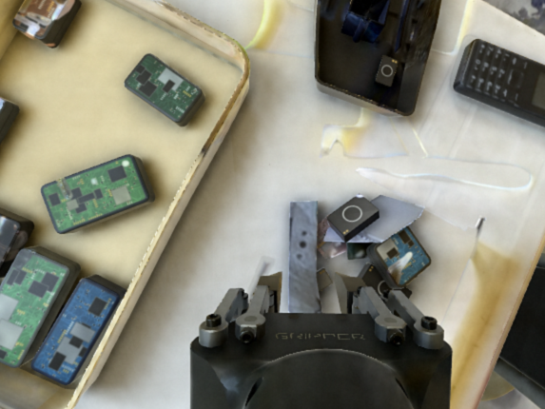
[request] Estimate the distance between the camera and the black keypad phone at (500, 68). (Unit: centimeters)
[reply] 25.0 centimeters.
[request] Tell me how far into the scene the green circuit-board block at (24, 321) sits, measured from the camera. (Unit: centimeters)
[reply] 24.7 centimeters.
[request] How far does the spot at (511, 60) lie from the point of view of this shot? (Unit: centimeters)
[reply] 25.0 centimeters.
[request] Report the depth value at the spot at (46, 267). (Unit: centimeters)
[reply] 24.7 centimeters.
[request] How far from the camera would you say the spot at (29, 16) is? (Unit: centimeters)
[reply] 25.1 centimeters.
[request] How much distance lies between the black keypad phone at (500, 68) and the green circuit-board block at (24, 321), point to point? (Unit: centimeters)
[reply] 42.7 centimeters.
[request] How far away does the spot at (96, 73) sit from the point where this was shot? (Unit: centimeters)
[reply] 26.5 centimeters.
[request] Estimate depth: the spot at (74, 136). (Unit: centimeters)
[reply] 26.4 centimeters.
